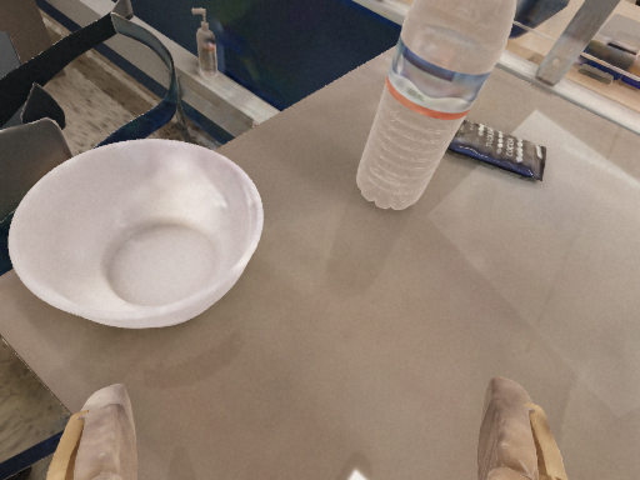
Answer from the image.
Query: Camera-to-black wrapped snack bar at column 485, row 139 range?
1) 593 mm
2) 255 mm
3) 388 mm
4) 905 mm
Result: 3
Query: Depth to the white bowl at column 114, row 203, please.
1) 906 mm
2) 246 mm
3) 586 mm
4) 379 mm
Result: 2
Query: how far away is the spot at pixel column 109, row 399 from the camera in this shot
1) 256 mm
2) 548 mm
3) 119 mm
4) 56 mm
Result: 3
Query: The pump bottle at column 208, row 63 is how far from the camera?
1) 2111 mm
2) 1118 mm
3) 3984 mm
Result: 2
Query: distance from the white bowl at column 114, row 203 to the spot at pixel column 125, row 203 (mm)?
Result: 7 mm
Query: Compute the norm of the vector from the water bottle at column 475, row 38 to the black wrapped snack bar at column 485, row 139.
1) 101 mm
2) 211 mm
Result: 2
